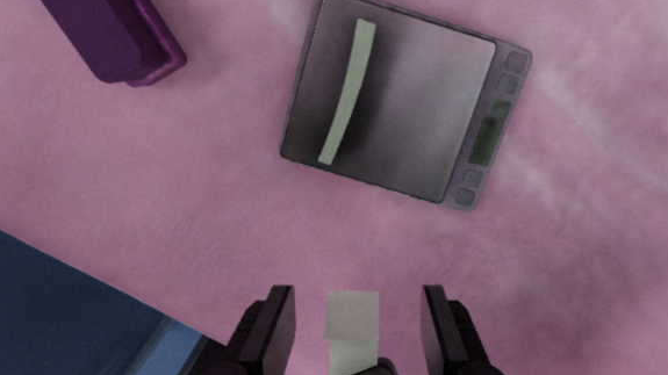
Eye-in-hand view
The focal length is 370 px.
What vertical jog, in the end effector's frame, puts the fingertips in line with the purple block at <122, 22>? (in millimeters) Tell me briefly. It's 107 mm up in the gripper's frame.
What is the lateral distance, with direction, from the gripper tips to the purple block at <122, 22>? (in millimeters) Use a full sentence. The left/right gap between the gripper fingers and the purple block at <122, 22> measures 115 mm left.
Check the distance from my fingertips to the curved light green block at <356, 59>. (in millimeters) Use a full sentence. Measured at the fingertips, my distance to the curved light green block at <356, 59> is 116 mm.
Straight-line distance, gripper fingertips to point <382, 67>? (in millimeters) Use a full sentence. Measured at the fingertips, my distance to point <382, 67> is 127 mm.
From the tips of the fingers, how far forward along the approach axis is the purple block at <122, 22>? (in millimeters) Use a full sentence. Along the gripper's pointing direction, the purple block at <122, 22> lies ahead of the fingertips by 72 mm.
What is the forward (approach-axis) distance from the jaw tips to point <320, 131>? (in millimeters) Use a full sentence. The remaining forward travel before the fingers are even with point <320, 131> is 95 mm.
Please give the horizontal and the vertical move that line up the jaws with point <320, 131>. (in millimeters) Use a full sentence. Lining the jaws up with point <320, 131> requires a translation of 24 mm left and 49 mm up.
